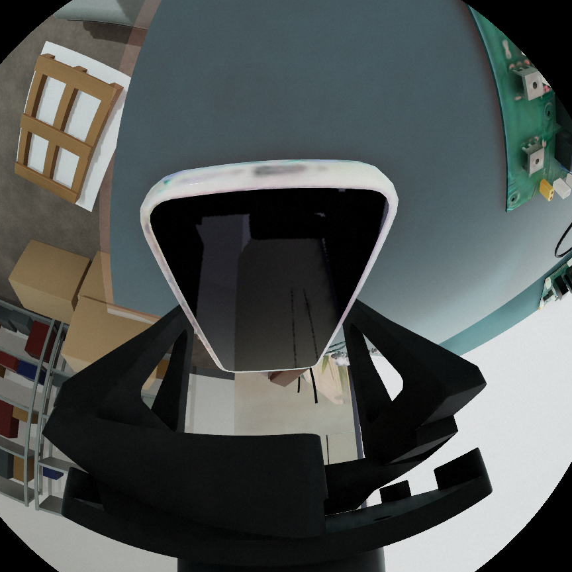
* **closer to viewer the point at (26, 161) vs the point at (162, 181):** The point at (162, 181).
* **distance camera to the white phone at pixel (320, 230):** 6.9 cm.
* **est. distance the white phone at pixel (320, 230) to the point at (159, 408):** 9.8 cm.
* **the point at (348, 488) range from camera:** 6.6 cm.
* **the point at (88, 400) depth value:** 4.0 cm.
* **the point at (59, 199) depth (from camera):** 70.8 cm.
